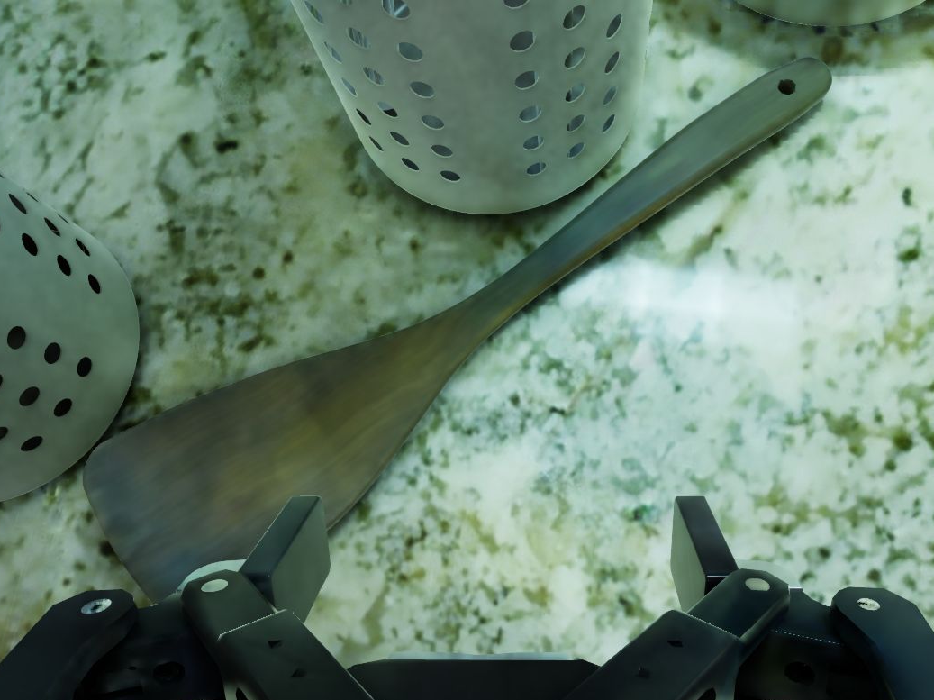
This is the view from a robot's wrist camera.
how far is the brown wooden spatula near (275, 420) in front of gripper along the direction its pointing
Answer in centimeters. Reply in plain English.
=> Along the tool axis, the brown wooden spatula near (275, 420) sits beyond the tool tip by 7.3 centimeters.
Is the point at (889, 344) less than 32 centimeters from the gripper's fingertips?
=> yes
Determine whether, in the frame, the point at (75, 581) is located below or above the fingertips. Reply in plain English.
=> In the frame, the point at (75, 581) is below the fingertips.
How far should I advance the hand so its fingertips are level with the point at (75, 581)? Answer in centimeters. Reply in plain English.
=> To be level with the point at (75, 581), the gripper must still advance 5.4 centimeters.
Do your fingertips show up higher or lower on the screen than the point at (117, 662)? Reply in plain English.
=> In the image, the fingertips appear higher than the point at (117, 662).
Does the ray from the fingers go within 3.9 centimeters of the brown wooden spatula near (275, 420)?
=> no
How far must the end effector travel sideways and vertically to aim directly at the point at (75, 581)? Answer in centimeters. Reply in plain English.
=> The horizontal and vertical correction to target the point at (75, 581) is 16.0 centimeters to the left and 5.6 centimeters down.
